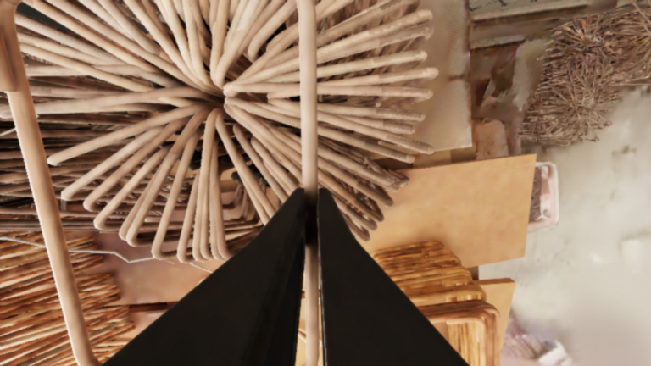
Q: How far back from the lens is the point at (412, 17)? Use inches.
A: 4.9
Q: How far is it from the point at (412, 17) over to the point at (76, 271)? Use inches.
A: 17.1
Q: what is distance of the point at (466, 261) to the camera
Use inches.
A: 14.0
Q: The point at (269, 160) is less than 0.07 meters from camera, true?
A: no
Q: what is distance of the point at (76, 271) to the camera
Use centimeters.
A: 31.2
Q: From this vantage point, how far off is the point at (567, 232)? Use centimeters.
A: 140.8
